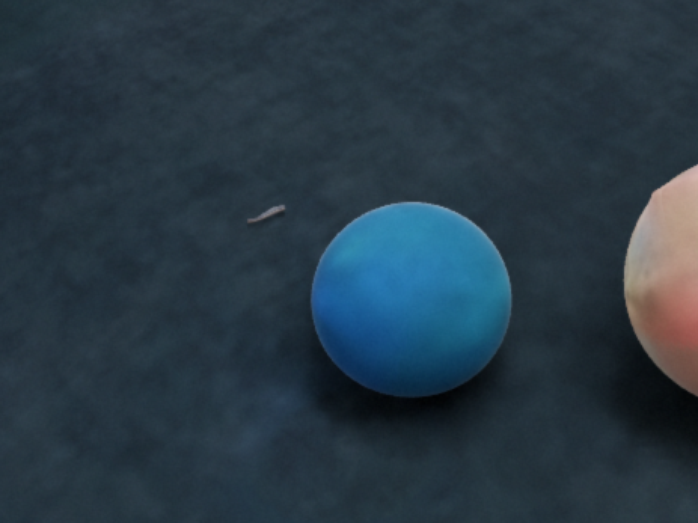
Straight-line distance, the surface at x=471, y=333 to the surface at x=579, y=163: ten centimetres.
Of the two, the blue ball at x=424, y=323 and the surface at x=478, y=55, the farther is the surface at x=478, y=55.
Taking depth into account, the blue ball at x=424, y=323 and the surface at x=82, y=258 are thirteen centimetres apart.
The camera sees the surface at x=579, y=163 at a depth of forty-five centimetres.
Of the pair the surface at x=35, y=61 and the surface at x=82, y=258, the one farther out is the surface at x=35, y=61.
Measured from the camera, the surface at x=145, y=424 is thirty-nine centimetres away.
